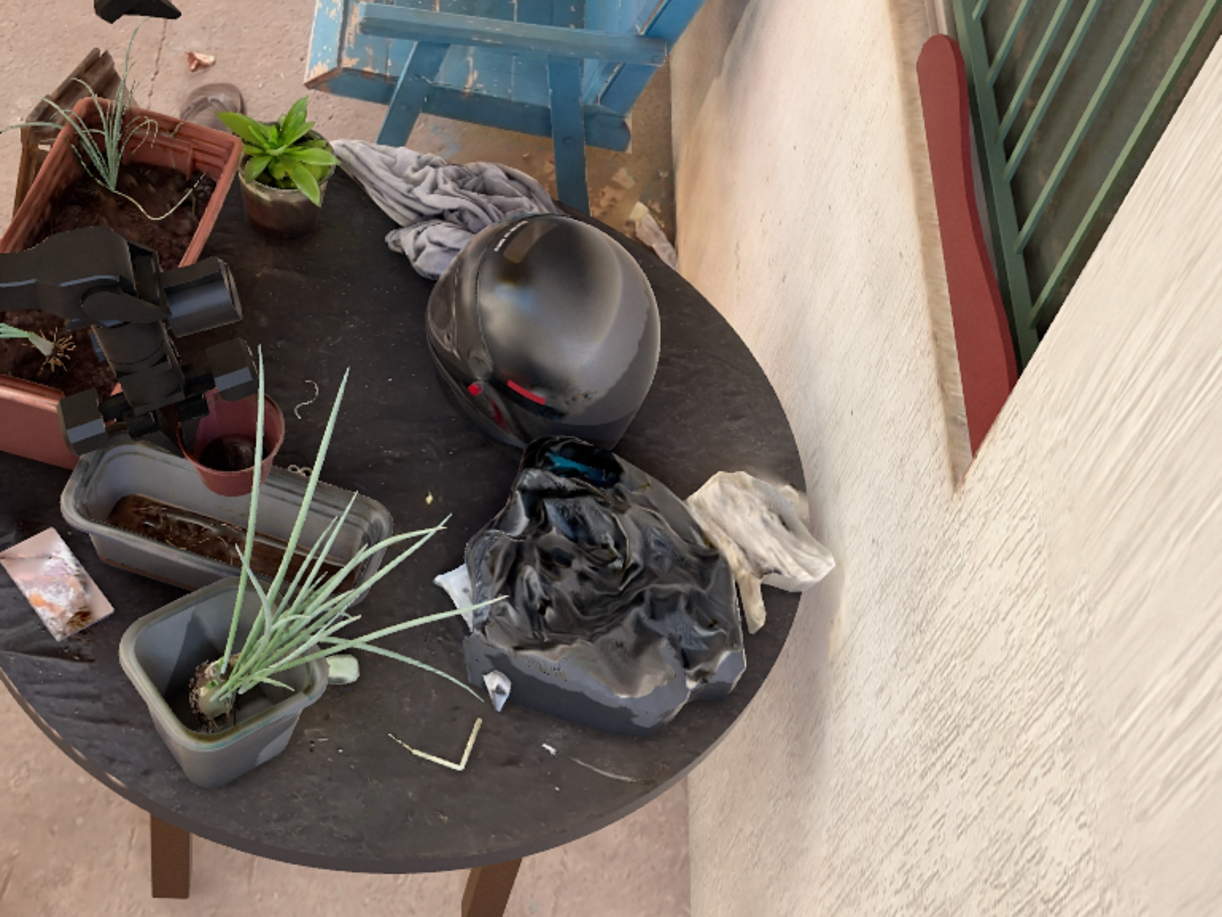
<question>2 feet: is the black plastic bag at 583,620 wider than that? True or false?</question>
<answer>False.</answer>
<question>Looking at the picture, what's the actual width of the black motorcycle helmet at 586,347? Report lengths in feet. Digits only.</question>
<answer>0.9</answer>
<question>Distance of the black motorcycle helmet at 586,347 from the lens? Report lengths in feet. Digits only.</question>
<answer>6.6</answer>
<question>Tell me the distance between the long terracotta planter at 85,169 and the black plastic bag at 583,620. Report lengths in feet. Digits only.</question>
<answer>2.7</answer>
<question>Please report the distance between the lens and the cream crumpled bag at 750,521. Report lengths in feet. Digits only.</question>
<answer>6.9</answer>
